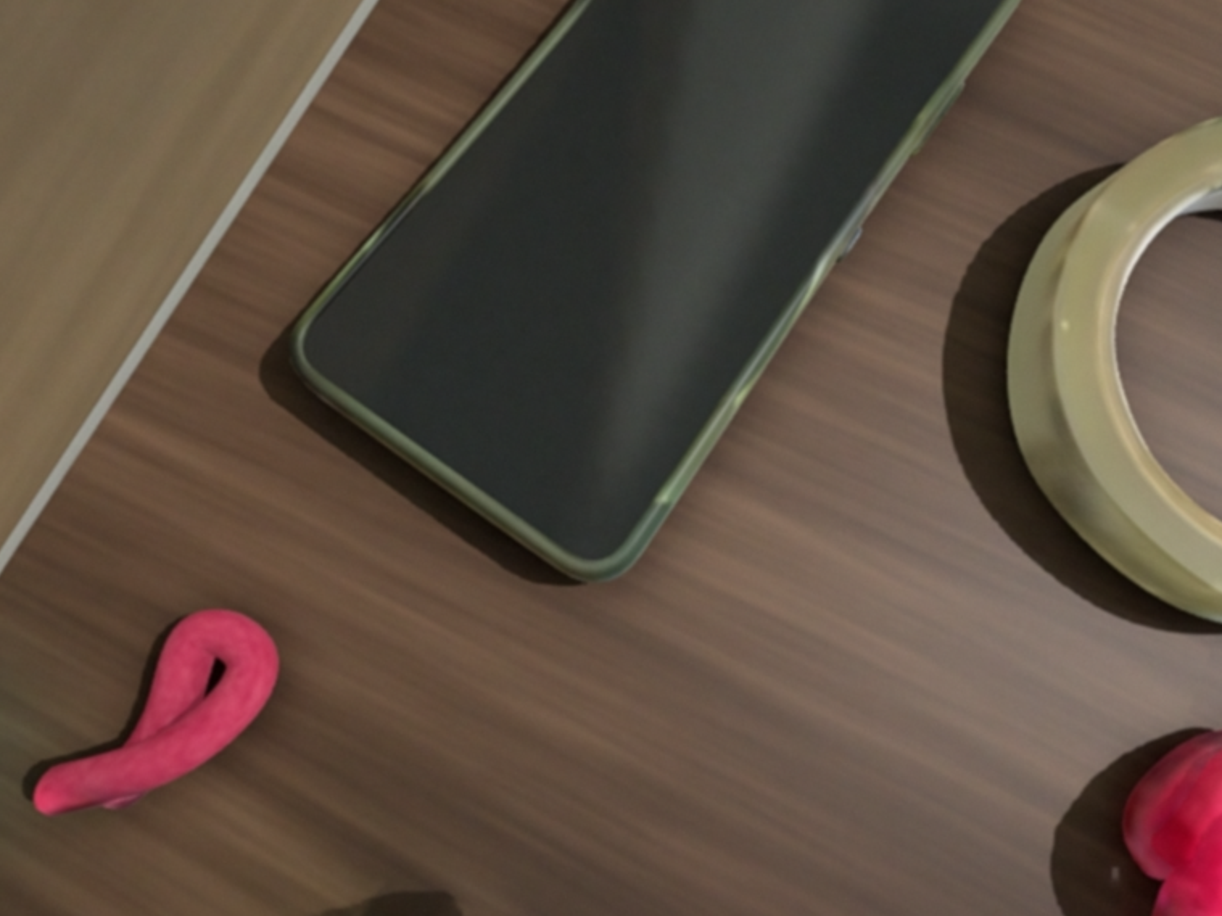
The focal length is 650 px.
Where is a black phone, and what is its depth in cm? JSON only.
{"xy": [685, 198], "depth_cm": 12.8}
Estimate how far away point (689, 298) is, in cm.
12.5
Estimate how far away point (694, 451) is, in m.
0.12
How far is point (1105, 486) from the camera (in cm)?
11.7
